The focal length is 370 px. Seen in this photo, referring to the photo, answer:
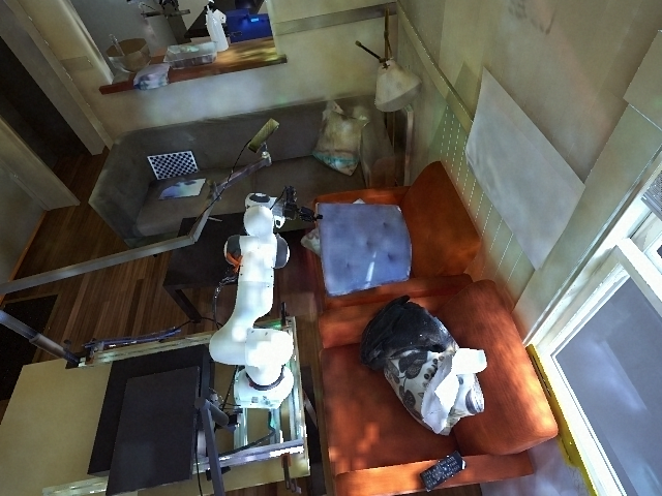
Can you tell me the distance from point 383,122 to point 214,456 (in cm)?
216.5

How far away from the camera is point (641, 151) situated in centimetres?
72.6

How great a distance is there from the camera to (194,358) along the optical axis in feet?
4.556

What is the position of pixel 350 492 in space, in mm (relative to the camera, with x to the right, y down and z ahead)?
(64, 824, 1231)

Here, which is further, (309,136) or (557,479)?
(309,136)

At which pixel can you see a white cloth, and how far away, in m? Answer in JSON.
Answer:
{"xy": [442, 402], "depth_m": 1.270}

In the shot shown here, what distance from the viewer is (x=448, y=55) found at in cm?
162.6

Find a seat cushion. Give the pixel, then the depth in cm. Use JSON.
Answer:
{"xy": [378, 233], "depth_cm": 164.8}

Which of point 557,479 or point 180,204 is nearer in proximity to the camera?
point 557,479

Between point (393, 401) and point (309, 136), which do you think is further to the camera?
point (309, 136)

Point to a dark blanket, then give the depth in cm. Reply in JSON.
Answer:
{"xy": [390, 336], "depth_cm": 142.5}

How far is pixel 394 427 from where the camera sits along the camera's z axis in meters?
1.520

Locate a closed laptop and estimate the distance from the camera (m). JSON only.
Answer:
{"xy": [158, 423], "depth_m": 1.231}

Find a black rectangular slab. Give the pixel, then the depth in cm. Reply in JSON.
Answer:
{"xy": [114, 381], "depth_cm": 136.1}

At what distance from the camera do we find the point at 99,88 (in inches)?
97.86

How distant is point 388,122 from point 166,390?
2.557 meters

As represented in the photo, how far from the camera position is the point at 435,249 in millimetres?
1765

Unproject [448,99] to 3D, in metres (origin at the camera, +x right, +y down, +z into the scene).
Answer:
(0.537, -0.679, 1.670)

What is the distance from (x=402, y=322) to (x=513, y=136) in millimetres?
756

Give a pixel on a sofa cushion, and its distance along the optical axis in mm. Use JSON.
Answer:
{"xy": [339, 146], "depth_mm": 2522}

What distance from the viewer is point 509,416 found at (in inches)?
47.84

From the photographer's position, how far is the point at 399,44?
250.7 centimetres

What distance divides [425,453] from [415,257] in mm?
911
